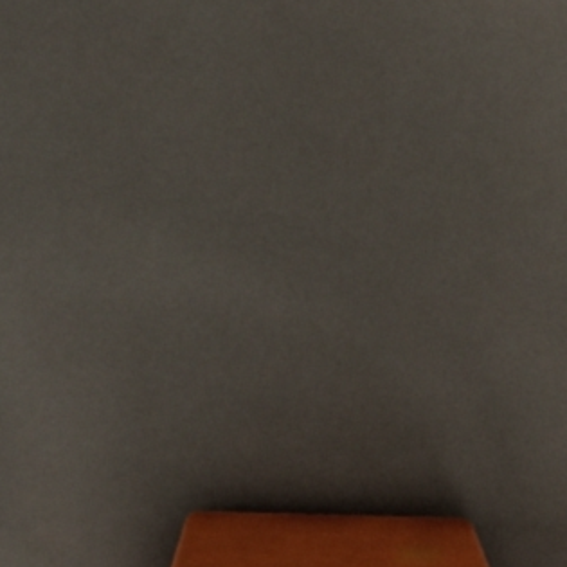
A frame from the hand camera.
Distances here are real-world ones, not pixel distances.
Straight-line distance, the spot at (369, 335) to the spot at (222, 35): 5.6 cm.
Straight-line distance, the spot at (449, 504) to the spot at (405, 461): 1.1 cm.
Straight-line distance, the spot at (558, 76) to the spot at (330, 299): 5.3 cm.
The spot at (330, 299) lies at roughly 20.9 cm from the camera.
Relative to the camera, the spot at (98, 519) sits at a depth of 21.5 cm.
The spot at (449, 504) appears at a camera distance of 21.3 cm.
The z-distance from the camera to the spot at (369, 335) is 20.9 cm.
